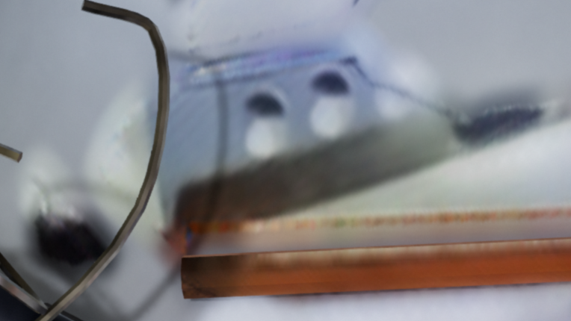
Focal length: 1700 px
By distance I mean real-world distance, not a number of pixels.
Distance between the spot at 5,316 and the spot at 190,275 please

~48 millimeters

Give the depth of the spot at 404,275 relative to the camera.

~330 millimeters

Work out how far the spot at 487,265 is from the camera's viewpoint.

~328 millimeters

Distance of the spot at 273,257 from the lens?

~333 millimeters

